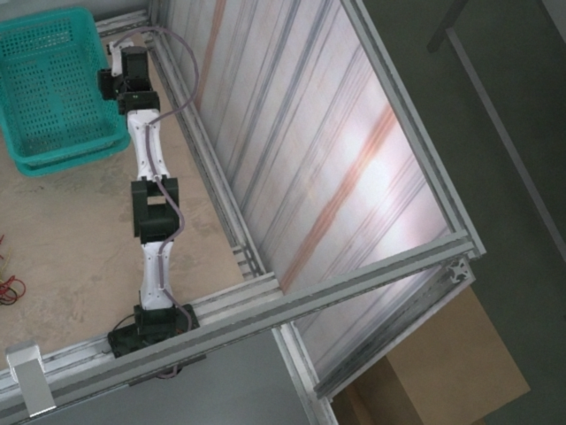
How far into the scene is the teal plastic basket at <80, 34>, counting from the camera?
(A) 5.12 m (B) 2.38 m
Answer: B
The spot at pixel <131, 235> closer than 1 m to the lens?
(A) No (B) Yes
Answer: A
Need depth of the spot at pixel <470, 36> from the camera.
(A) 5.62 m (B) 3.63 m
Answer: B
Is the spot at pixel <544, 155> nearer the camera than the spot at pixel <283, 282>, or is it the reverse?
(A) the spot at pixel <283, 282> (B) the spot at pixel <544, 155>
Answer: A
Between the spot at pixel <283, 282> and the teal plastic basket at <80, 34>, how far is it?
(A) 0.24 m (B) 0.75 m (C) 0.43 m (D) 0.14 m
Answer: B
